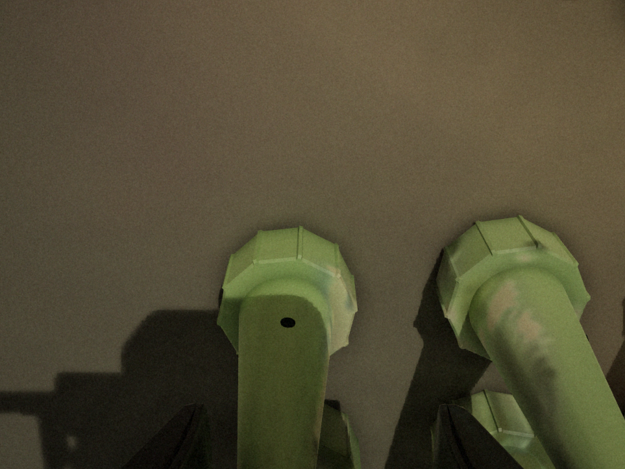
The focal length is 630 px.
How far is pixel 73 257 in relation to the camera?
15.4 centimetres

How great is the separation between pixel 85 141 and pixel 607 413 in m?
0.117

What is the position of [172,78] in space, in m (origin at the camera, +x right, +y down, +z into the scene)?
(-0.030, -0.033, 0.135)

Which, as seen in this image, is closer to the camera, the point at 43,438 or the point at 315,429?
the point at 315,429

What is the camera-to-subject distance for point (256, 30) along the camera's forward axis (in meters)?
0.130

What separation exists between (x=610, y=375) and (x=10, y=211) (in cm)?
15.9

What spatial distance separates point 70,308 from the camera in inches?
6.33

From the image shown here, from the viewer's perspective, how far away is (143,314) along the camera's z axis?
6.36 inches

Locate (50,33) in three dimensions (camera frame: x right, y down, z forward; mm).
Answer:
(-55, -42, 131)

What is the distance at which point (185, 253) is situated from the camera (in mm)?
154

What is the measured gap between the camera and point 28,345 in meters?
0.166

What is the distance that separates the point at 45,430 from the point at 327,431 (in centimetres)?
8.2

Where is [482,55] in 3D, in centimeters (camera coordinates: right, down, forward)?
(3.6, -3.7, 13.3)

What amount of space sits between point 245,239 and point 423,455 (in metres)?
0.085

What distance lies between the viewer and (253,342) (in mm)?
123

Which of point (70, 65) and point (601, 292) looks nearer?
point (70, 65)

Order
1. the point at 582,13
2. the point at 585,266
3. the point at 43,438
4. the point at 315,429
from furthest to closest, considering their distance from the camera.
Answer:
1. the point at 43,438
2. the point at 585,266
3. the point at 582,13
4. the point at 315,429

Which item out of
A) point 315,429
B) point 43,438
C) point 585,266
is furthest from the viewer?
point 43,438

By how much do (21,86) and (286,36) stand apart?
0.058m

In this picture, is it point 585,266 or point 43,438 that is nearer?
point 585,266

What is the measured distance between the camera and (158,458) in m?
0.079

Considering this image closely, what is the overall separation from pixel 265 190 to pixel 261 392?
52mm

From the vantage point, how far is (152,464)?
0.255ft
